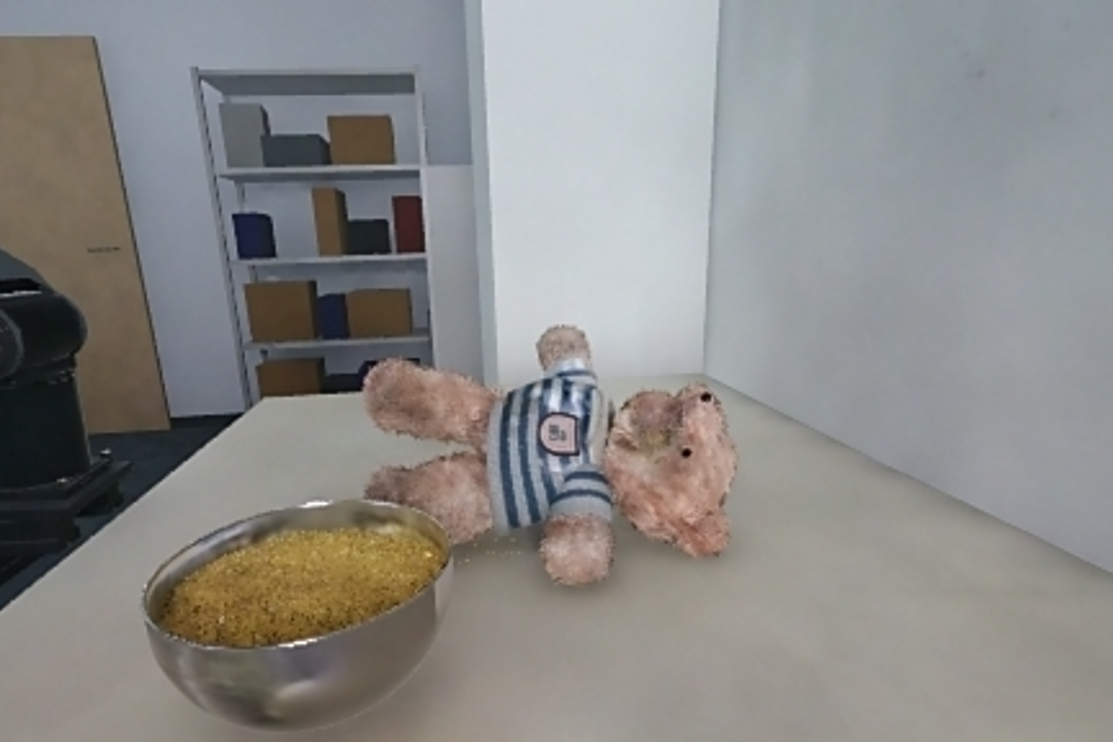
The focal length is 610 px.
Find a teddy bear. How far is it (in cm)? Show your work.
Pixel: (555, 436)
Edges: (435, 456), (736, 456)
Size in pixels = 736 - 435 = 301 px
Physical size ≈ 21.3 cm
Distance = focal length · physical size / size in pixels = 610 · 21.3 / 301 = 43.2 cm
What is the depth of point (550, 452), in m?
0.43
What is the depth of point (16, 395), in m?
0.47
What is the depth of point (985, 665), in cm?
30.8
